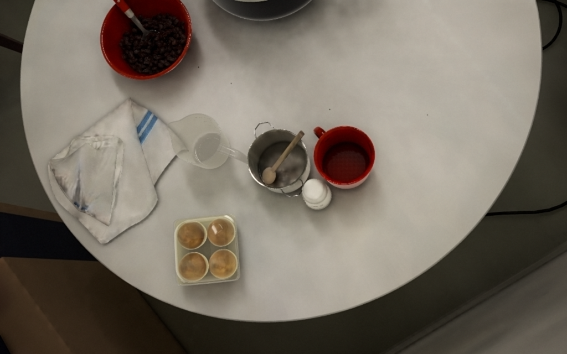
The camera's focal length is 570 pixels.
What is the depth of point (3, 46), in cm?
177.9
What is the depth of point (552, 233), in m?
1.585
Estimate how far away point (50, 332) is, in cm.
117.3
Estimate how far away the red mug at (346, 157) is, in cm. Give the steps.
Physical span: about 9.0 cm
Opposite edges: (314, 157), (374, 157)
Span in pixels = 374 - 314 = 60 px
Depth = focal length * physical span / span in pixels = 570 * 9.0 / 60 = 85.5 cm
